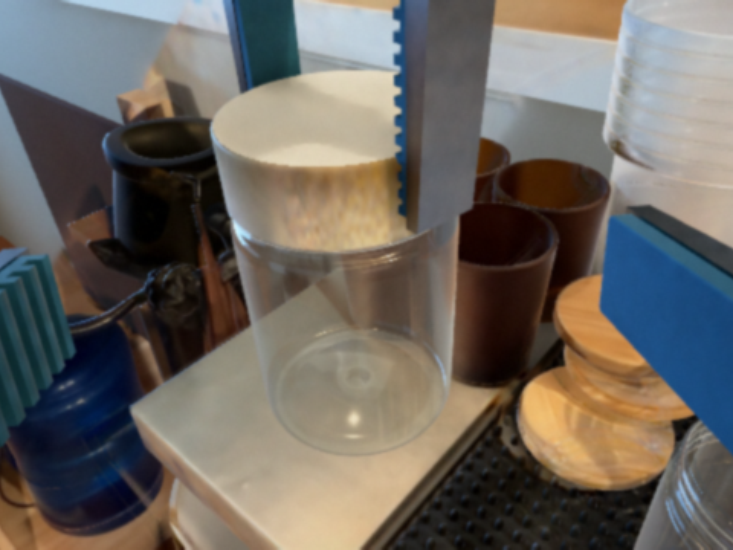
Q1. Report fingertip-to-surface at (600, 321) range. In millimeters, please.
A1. 244 mm

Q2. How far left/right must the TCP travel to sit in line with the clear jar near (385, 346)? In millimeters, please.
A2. right 12 mm

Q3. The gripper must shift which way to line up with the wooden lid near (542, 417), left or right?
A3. right

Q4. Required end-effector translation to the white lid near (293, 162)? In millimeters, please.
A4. left 8 mm, up 9 mm and forward 41 mm

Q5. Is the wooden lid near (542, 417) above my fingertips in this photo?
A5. no

